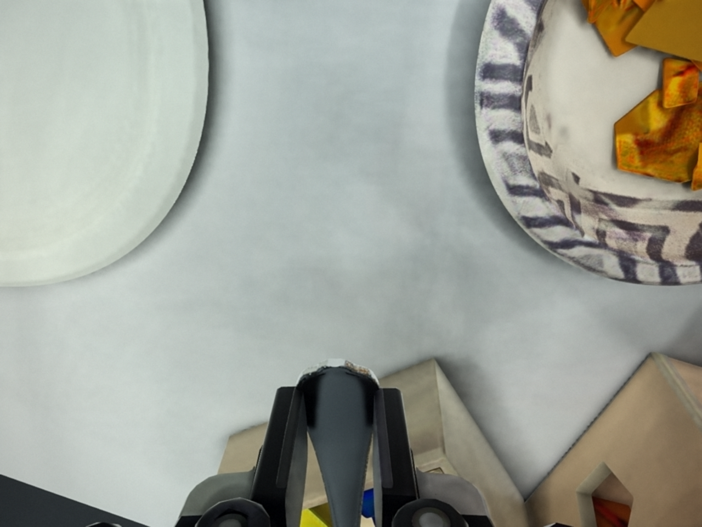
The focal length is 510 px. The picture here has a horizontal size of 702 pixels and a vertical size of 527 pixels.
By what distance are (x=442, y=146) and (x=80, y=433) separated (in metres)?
0.267

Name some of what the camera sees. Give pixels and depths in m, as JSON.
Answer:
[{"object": "corn chip", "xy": [683, 93], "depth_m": 0.178}, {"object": "spatula", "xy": [336, 400], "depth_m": 0.118}]

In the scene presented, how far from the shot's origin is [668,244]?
18.5 cm

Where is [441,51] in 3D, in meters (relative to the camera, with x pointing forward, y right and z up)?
(0.182, 0.032, 0.076)

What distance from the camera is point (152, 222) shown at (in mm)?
208

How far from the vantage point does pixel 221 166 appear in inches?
8.22

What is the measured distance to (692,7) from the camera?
15.9 cm

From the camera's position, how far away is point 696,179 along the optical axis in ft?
0.619

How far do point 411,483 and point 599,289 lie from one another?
17.8 centimetres

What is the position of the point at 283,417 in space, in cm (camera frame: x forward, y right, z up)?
(10.8, -1.4, -3.3)

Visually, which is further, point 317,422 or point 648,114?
point 648,114

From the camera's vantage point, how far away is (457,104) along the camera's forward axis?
0.191 metres

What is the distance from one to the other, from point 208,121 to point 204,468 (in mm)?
219

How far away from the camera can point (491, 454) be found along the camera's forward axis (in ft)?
0.926

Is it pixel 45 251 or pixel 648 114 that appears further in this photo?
pixel 45 251

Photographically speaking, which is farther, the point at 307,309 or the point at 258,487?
the point at 307,309

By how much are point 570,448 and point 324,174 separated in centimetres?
21.2

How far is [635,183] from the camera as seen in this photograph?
0.200m
